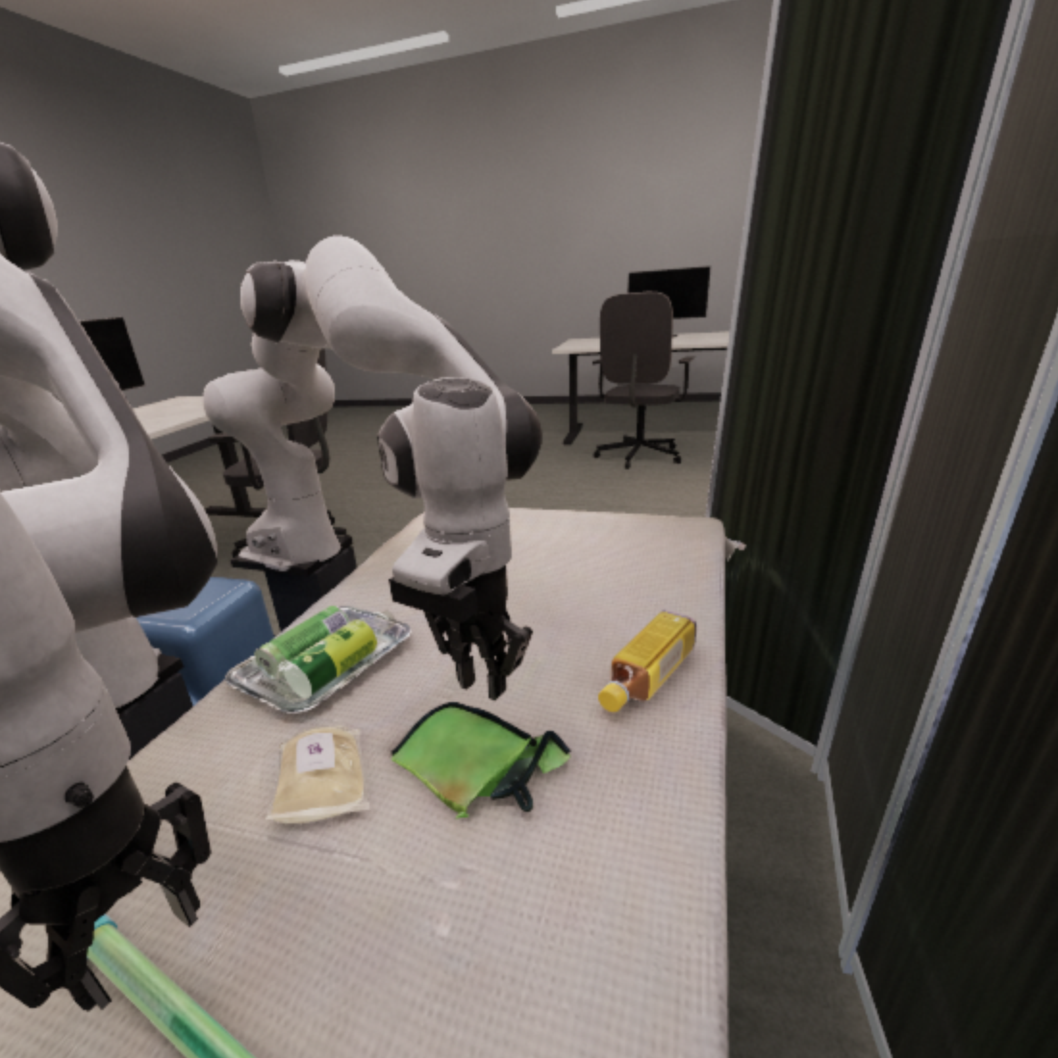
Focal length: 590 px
Looking at the plastic food bag, how wide is it? The real-world width of the plastic food bag is close to 3.9 inches.
How far does the green cloth at (474, 749) lie from the point of view of this shot? Relative to the camera, the green cloth at (474, 749) sits at a depth of 27.0 inches.
From the camera, how far is the plastic food bag? The plastic food bag is at a depth of 25.5 inches.
